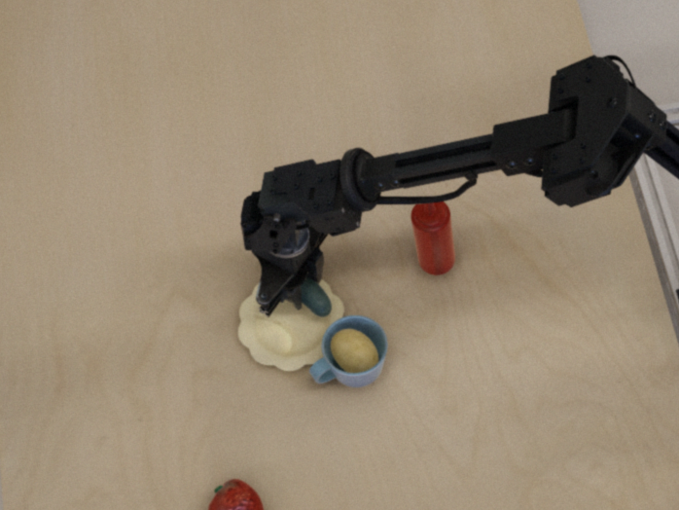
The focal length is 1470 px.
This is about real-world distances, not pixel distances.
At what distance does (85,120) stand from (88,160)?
48 millimetres

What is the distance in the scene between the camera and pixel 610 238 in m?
1.35

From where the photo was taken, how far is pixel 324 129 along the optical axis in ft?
4.68

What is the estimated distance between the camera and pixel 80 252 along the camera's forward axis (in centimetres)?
137.9

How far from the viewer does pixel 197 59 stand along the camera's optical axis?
1.48 m

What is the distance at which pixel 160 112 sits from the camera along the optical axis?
57.11 inches

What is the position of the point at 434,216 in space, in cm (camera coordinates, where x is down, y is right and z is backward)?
(-3.3, 8.2, -126.6)

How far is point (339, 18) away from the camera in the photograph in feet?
4.90

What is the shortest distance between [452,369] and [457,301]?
0.07 meters

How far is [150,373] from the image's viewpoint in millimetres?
1314

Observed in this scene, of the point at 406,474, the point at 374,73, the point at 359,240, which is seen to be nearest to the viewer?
the point at 406,474

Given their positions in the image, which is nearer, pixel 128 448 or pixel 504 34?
pixel 128 448

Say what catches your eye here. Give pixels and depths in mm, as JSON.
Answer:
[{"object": "teal cucumber", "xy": [314, 301], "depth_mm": 1299}, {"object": "red squeeze bottle", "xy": [439, 223], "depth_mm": 1264}, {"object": "red strawberry", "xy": [239, 499], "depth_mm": 1210}]

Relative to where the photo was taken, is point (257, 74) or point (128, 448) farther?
point (257, 74)

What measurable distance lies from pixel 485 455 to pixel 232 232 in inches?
12.63

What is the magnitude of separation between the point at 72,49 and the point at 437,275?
0.46 meters

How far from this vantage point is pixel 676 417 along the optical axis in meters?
1.26

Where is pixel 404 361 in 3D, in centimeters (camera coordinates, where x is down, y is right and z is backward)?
(9.5, 5.7, -130.3)
